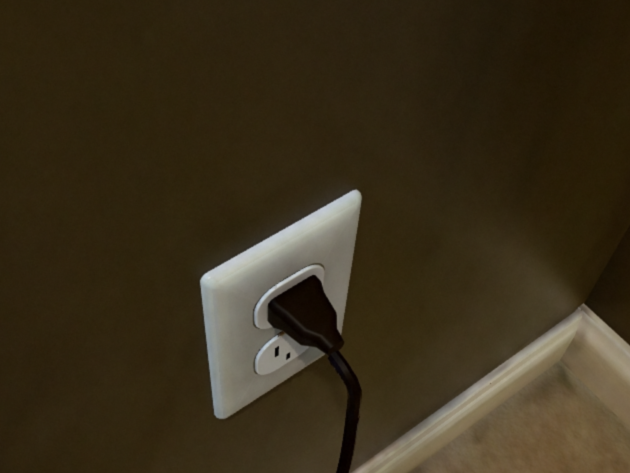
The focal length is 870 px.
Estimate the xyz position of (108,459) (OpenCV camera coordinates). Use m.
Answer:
(-0.082, 0.089, 0.343)

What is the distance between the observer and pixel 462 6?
280 millimetres

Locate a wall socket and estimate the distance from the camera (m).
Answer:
(240, 292), 0.306 m

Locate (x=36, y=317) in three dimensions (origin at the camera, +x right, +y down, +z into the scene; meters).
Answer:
(-0.080, 0.023, 0.250)

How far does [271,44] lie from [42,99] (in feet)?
0.212

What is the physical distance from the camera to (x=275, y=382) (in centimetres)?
38.3

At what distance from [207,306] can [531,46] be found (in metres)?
0.155

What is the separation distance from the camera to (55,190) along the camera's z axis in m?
0.220

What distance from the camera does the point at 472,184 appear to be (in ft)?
1.257

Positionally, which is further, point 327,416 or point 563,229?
point 563,229

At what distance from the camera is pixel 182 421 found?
36.2cm

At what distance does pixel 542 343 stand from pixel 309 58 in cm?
47.5

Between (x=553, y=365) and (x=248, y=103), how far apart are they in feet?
1.816

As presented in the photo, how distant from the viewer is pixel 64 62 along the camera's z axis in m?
0.194

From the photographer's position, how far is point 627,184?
0.535m

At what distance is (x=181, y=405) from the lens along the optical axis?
35.1 centimetres

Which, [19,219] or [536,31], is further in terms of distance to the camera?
[536,31]

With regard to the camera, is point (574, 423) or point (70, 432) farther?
point (574, 423)
